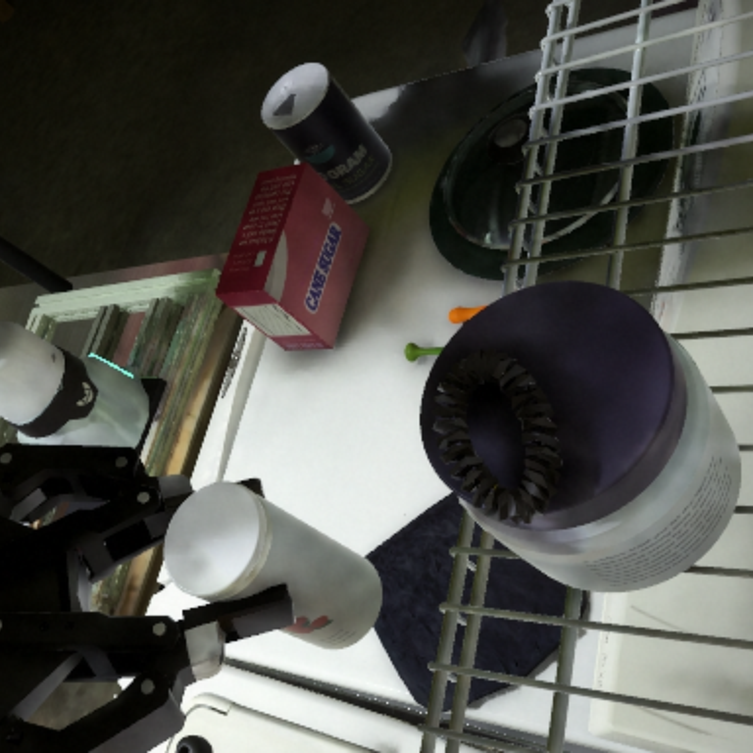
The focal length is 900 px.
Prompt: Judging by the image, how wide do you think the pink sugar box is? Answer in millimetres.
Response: roughly 137mm

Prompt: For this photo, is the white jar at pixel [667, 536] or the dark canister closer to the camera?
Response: The white jar is the nearer one.

